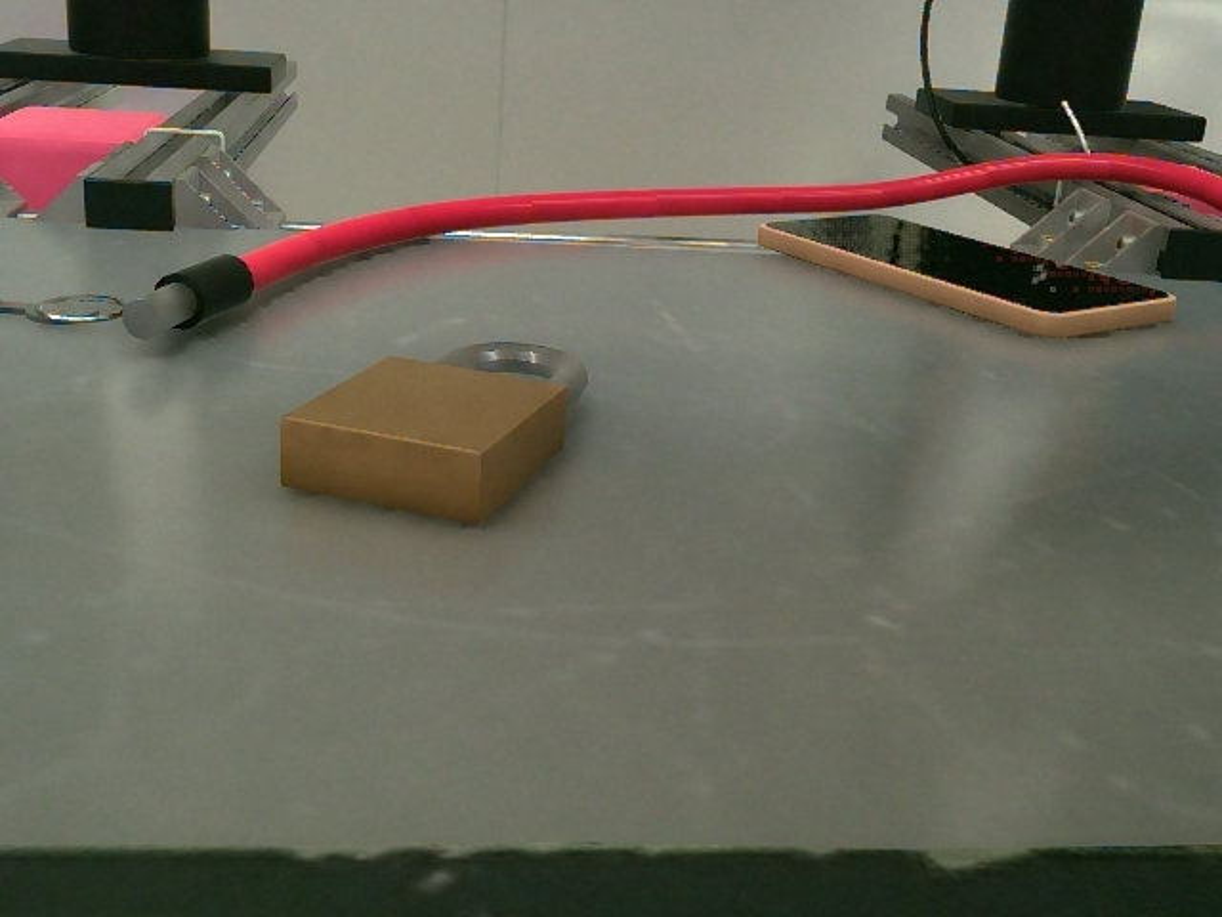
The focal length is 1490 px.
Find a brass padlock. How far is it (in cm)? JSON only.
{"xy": [459, 459], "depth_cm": 30.0}
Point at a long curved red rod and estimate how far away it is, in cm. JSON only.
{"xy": [186, 293], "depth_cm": 40.7}
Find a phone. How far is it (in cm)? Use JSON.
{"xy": [1070, 298], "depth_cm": 49.6}
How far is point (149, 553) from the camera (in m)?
0.283
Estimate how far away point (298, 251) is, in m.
0.475
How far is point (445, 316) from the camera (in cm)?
45.5
